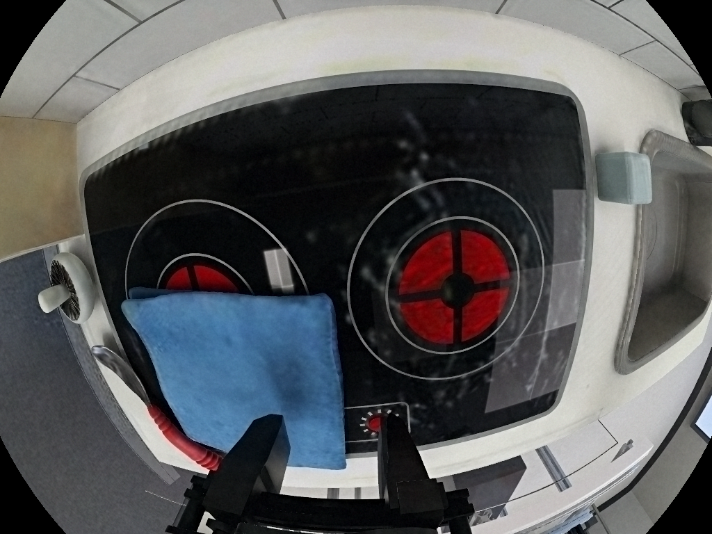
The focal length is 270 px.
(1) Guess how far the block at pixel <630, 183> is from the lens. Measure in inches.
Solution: The camera is 2.8 inches from the block at pixel <630, 183>.
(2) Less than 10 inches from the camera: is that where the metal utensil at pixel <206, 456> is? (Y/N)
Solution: Y.
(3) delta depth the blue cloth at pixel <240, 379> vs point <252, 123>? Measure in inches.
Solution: About 0.8 inches.
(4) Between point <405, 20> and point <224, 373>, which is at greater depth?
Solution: Point <224, 373> is deeper.
